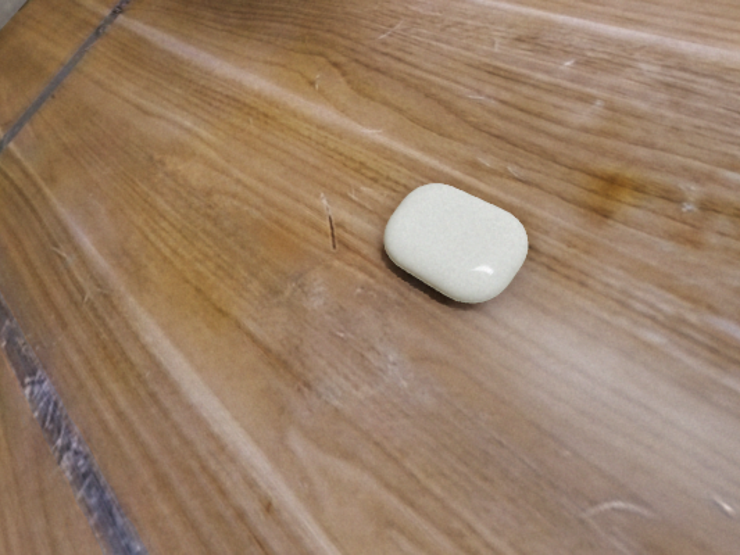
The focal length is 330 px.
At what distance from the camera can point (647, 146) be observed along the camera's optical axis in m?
0.16

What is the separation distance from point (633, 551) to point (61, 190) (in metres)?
0.42

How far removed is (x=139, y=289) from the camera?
0.674 feet

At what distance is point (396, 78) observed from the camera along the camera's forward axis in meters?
0.20

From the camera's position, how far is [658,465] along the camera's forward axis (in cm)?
12.2

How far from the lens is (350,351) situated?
160 millimetres

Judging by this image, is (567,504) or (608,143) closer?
(567,504)

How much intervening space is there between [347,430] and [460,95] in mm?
189

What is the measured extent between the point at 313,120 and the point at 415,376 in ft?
0.56

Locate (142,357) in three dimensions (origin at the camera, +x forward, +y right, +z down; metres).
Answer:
(0.189, -0.140, 0.049)

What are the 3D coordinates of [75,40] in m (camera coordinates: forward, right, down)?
(0.334, -0.324, -0.259)

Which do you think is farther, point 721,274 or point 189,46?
point 189,46

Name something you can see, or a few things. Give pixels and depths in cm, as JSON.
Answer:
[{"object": "small white case", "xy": [429, 233], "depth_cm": 14.4}]

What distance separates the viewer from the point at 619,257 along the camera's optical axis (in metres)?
0.14

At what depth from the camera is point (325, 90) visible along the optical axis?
0.710 ft

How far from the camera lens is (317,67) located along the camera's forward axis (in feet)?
0.74

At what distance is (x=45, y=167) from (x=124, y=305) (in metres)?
0.20

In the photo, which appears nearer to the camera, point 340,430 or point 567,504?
point 567,504
